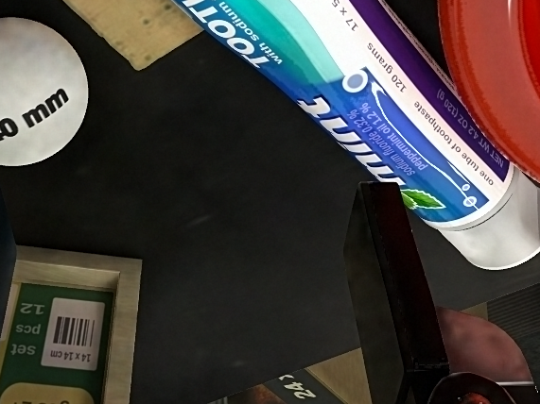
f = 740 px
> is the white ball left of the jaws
yes
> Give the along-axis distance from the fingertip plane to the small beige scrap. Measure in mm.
about 77 millimetres
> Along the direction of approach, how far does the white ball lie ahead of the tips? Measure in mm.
about 41 millimetres
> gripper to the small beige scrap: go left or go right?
left
